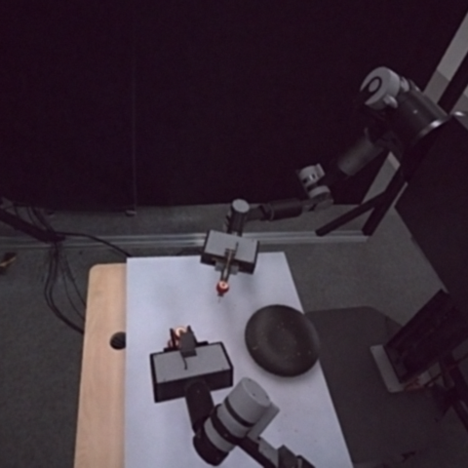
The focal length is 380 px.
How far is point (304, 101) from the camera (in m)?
1.825
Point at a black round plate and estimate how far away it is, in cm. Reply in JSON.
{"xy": [268, 331], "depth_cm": 102.9}
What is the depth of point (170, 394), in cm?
65.7
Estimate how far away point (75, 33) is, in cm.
133.3
